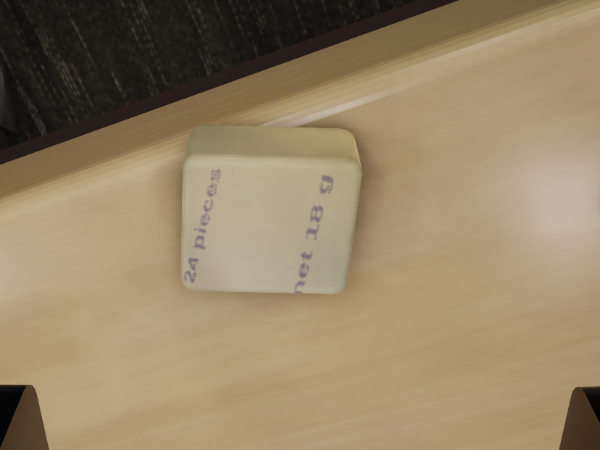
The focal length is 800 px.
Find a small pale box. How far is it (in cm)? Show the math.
Position in the image: (257, 183)
Endpoints: (182, 207), (356, 211)
Size in the image = √((356 - 182)² + (211 - 207)²) = 174 px
Actual size ≈ 4.3 cm
Depth = focal length · actual size / size in the image = 800 · 4.3 / 174 = 19.8 cm
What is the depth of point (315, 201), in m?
0.194
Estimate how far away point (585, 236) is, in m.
0.226
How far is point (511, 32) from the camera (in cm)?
19.8
